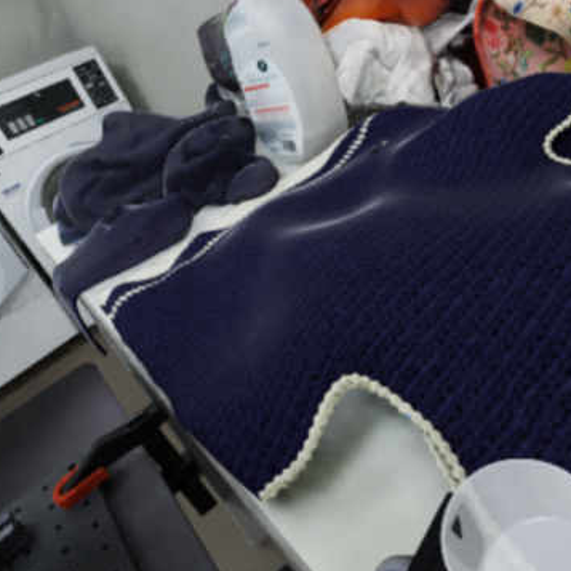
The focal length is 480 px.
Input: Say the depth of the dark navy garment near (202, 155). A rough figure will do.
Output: 27 in
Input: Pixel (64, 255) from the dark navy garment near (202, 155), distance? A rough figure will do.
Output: 11 in
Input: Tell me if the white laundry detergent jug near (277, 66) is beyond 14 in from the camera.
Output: yes
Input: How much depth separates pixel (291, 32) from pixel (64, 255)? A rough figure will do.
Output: 6 in
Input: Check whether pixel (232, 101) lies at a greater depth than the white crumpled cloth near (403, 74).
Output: yes
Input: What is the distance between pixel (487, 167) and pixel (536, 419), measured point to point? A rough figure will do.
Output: 10 in
